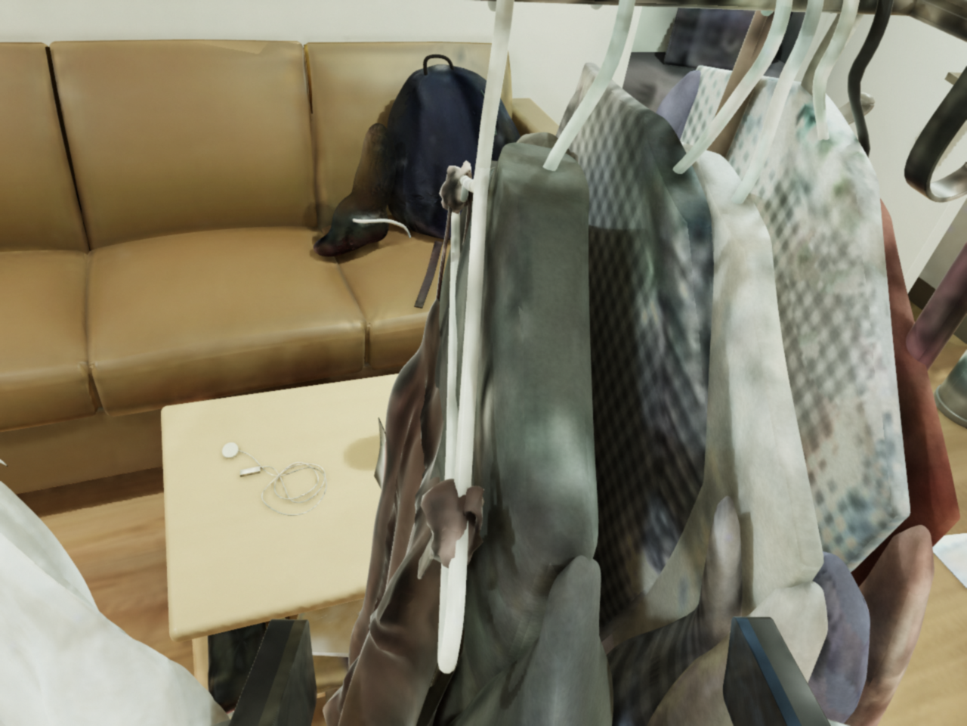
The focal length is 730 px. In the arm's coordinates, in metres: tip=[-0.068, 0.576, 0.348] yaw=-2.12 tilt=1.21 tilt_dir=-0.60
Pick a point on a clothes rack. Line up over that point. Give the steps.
Clothes rack: pixel (917, 162)
Where the gripper would land: below the image
Gap right in the image ≈ 0.236 m
Gap up in the image ≈ 0.290 m
Image right, in the arm's axes = (cos(yaw), sin(yaw)) = (cos(-2.12), sin(-2.12)) = (-0.522, -0.853)
Image up, in the arm's axes = (-sin(yaw), cos(yaw)) = (0.853, -0.522)
Move = gap right × image right + gap up × image up = 0.236 × (-0.522, -0.853) + 0.290 × (0.853, -0.522) = (0.124, -0.353) m
New position = tip + move = (-0.068, 0.576) + (0.124, -0.353) = (0.056, 0.223) m
Length of the move = √(0.124² + (-0.353)²) = 0.374 m
Lined up already (within 0.02 m)? 0.374 ≥ 0.02, so no
